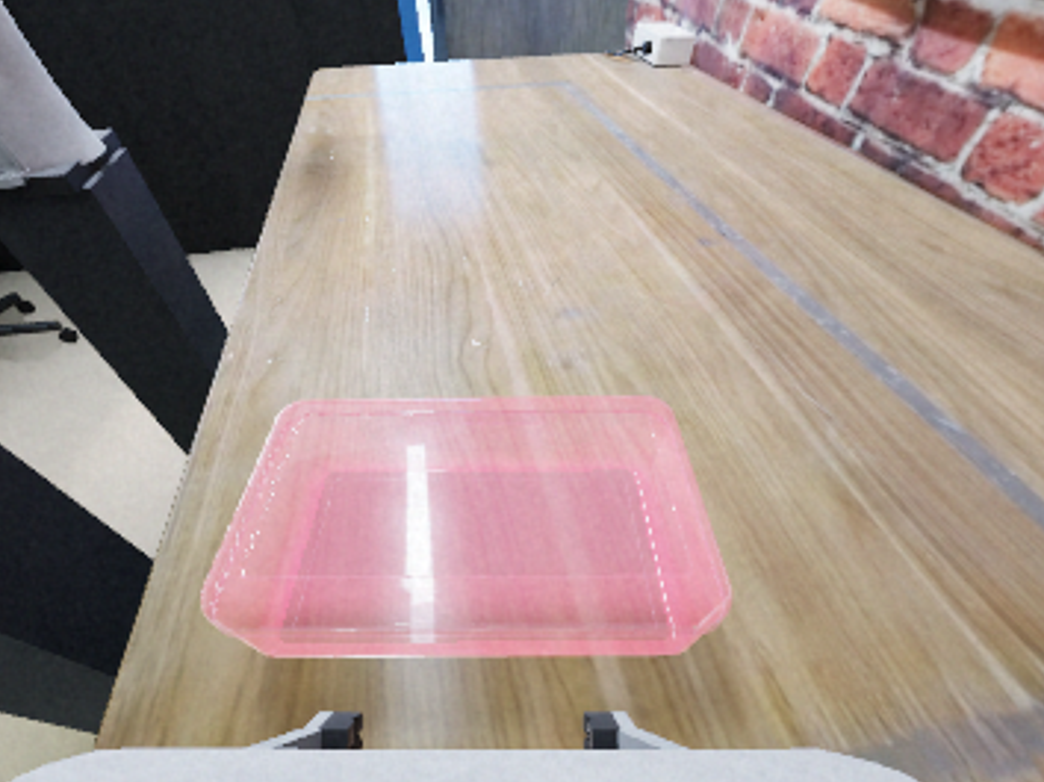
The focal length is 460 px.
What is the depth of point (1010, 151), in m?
0.444
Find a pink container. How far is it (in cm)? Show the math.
Position in the image: (411, 556)
Opposite edges: (227, 529), (710, 523)
Size in pixels = √((710 − 227)² + (529 − 523)²) = 483 px
Real size ≈ 19.7 cm
Depth = focal length × real size ÷ size in pixels = 460 × 19.7 ÷ 483 = 18.8 cm
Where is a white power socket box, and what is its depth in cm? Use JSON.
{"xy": [647, 36], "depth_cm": 90.6}
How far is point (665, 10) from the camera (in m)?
0.957
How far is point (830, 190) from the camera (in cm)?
52.7
